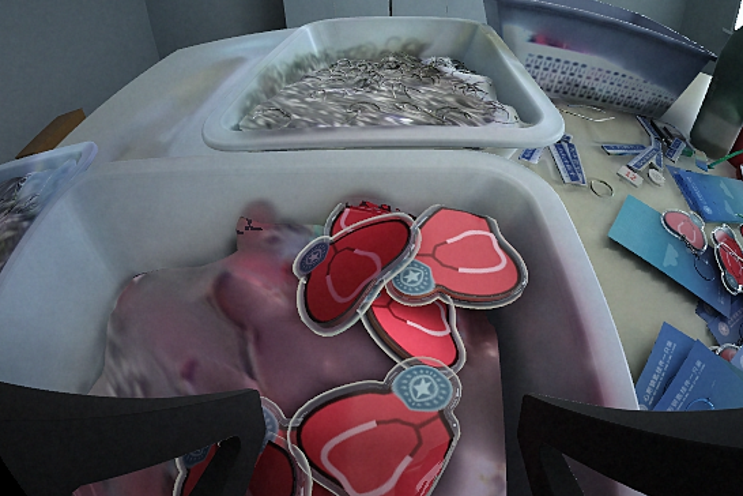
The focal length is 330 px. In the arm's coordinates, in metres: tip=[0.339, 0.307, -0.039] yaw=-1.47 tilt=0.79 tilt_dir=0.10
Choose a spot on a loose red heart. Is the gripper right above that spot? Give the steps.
Loose red heart: at (383, 457)
Spot straight below the gripper: (391, 430)
Offset right in the picture ≈ -0.002 m
Offset up in the picture ≈ -0.009 m
Picture right, in the arm's axes = (cos(yaw), sin(yaw)) = (cos(-1.47), sin(-1.47)) = (0.101, -0.995)
Picture up, in the arm's axes = (-sin(yaw), cos(yaw)) = (0.995, 0.101)
Move = offset right × picture right + offset up × picture up = -0.002 × (0.101, -0.995) + (-0.009) × (0.995, 0.101) = (-0.009, 0.001) m
New position = tip + move = (0.339, 0.307) + (-0.009, 0.001) = (0.330, 0.308) m
Length of the move = √((-0.009)² + 0.001²) = 0.009 m
Lined up (within 0.02 m)? 0.009 < 0.02, so yes
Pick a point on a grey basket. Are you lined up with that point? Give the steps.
Grey basket: at (585, 36)
Spot straight below the gripper: (391, 430)
Offset right in the picture ≈ 0.228 m
Offset up in the picture ≈ 0.367 m
Picture right, in the arm's axes = (cos(yaw), sin(yaw)) = (cos(-1.47), sin(-1.47)) = (0.101, -0.995)
Picture up, in the arm's axes = (-sin(yaw), cos(yaw)) = (0.995, 0.101)
Move = offset right × picture right + offset up × picture up = 0.228 × (0.101, -0.995) + 0.367 × (0.995, 0.101) = (0.388, -0.190) m
New position = tip + move = (0.339, 0.307) + (0.388, -0.190) = (0.727, 0.117) m
Length of the move = √(0.388² + (-0.190)²) = 0.432 m
Lined up (within 0.02 m)? 0.432 ≥ 0.02, so no
